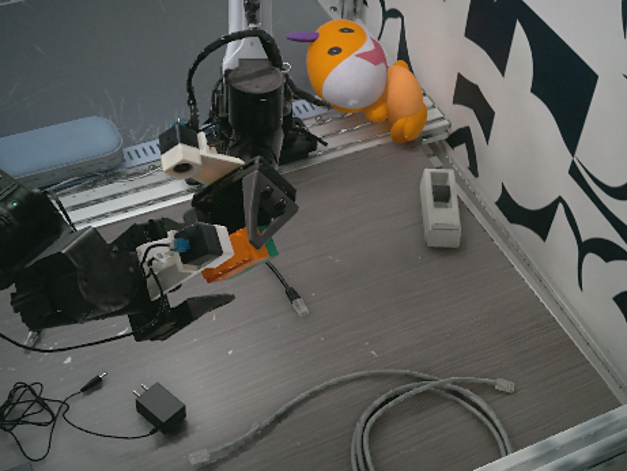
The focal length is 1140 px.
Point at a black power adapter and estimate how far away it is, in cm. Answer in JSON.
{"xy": [172, 411], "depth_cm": 129.9}
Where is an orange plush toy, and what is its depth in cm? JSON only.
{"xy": [373, 87], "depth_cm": 164.9}
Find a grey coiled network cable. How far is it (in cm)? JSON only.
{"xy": [506, 387], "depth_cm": 138.6}
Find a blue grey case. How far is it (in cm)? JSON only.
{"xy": [27, 166], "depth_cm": 151.7}
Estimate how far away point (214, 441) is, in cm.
130.8
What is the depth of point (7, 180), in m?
1.01
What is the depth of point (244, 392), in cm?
135.8
